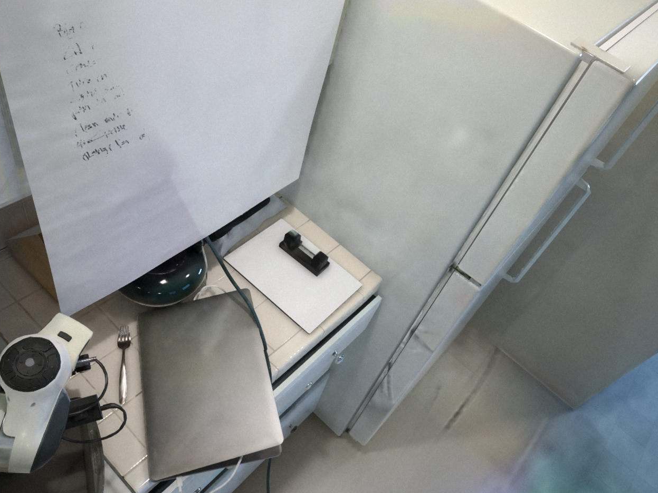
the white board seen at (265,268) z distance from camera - 134 cm
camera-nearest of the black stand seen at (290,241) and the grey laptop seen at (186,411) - The grey laptop
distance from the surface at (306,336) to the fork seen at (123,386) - 41 cm
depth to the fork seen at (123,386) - 107 cm
